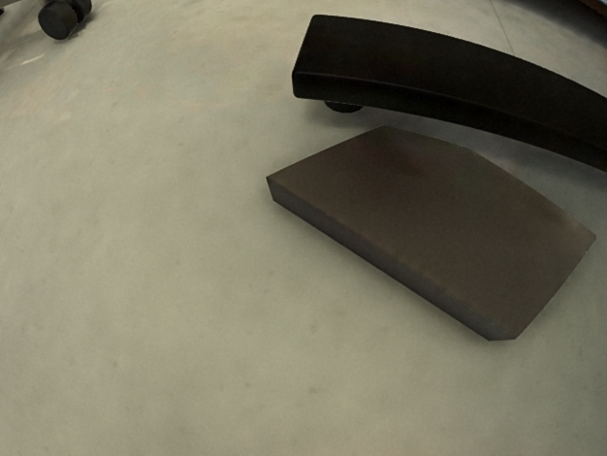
Operator: I'm trying to figure out if the dark flat slab near (443, 237) or the spot at (252, 47) is closer to the camera. Which? Format: JSON
Robot: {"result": "dark flat slab near (443, 237)"}
Operator: checking depth order, the spot at (192, 222) or the spot at (234, 354) nearer the camera? Format: JSON
Robot: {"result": "spot at (234, 354)"}
Operator: How far away does the spot at (230, 426) sit from the point where this was shot? Use inches. Format: JSON
Robot: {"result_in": 5.3}
